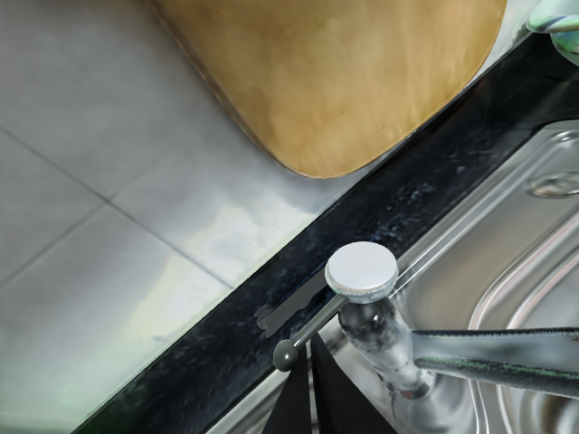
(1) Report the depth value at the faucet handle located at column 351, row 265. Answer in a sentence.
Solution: The faucet handle located at column 351, row 265 appears at a camera distance of 0.108 metres.
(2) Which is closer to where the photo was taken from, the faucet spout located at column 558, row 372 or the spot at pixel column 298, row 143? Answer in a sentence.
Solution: The faucet spout located at column 558, row 372 and the spot at pixel column 298, row 143 differ in depth, and the closer of them is the faucet spout located at column 558, row 372.
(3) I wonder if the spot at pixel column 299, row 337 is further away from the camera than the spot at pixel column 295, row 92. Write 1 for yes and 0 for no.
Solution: 0
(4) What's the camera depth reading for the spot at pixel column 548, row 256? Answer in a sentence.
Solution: The camera sees the spot at pixel column 548, row 256 at a depth of 0.144 metres.
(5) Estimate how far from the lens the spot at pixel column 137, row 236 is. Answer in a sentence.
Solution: Measured from the camera, the spot at pixel column 137, row 236 is 0.168 metres away.
